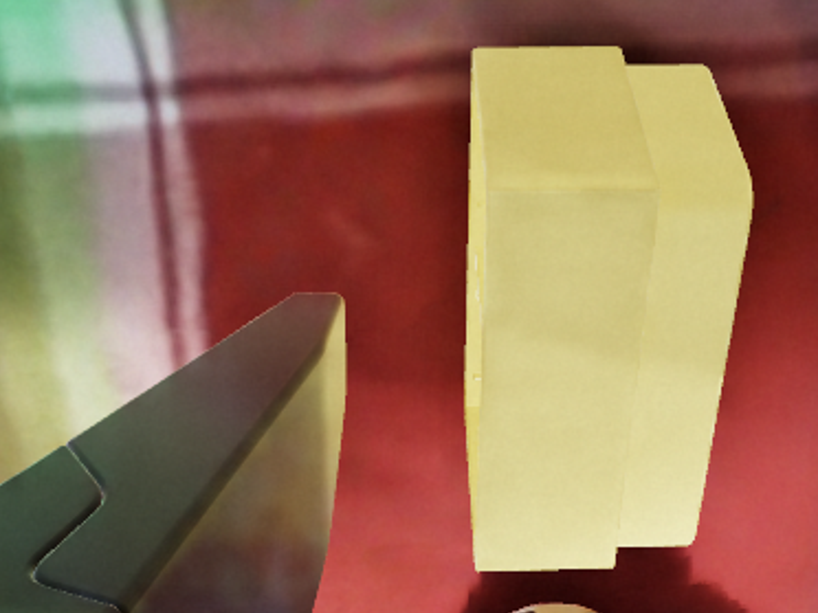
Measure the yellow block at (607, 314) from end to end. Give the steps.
True size ~ 4.9 cm
Opposite edges: (602, 569), (613, 46)
Apparent size = sqrt((613 - 602)**2 + (569 - 46)**2) = 523 px
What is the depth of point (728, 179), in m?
0.10
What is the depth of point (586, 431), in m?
0.11
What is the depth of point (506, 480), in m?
0.12
